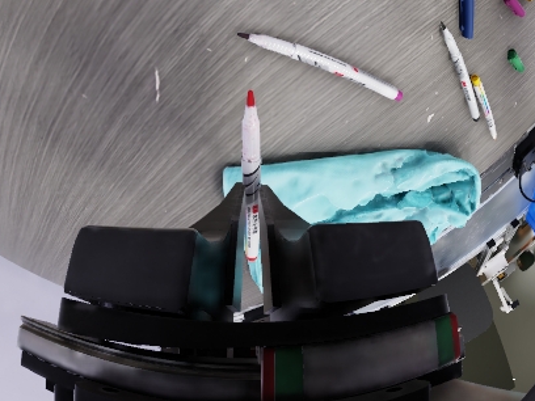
Is the blue pen cap at [466, 15] within a radius of 330 millimetres around the gripper fingertips? Yes or no?
=> Yes
how far ahead along the gripper direction is the white pen at [468, 93]
=> 84 millimetres
Does the white pen at [468, 93] appear on the left or right relative to the tool tip?
=> Right
